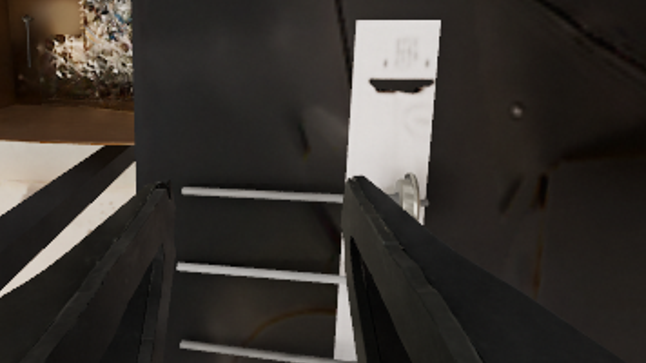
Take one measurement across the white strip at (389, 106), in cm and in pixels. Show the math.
Actual size ≈ 4.7 cm
Opposite edges: (350, 104), (433, 109)
Size in pixels = √((433 − 350)² + (109 − 104)²) = 83 px
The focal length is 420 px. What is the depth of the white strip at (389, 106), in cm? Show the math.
Depth = focal length × actual size ÷ size in pixels = 420 × 4.7 ÷ 83 = 23.8 cm
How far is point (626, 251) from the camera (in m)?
0.256
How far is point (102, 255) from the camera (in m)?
0.065
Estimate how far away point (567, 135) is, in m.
0.242
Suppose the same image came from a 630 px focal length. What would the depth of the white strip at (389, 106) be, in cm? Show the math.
Depth = focal length × actual size ÷ size in pixels = 630 × 4.7 ÷ 83 = 35.7 cm
